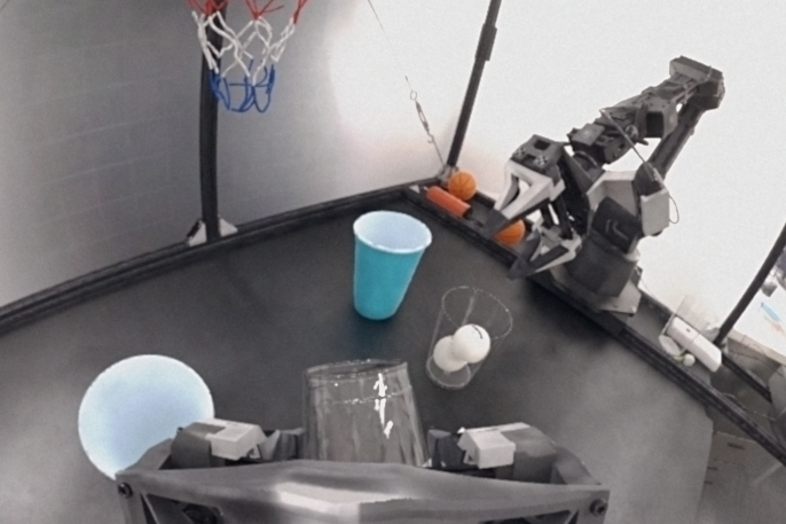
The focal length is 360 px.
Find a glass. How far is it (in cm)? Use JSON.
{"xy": [447, 354], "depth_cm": 35.1}
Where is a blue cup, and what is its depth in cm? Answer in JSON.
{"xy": [382, 268], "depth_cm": 38.8}
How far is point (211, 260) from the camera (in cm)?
47.6
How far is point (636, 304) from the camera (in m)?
0.511
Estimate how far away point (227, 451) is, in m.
0.098
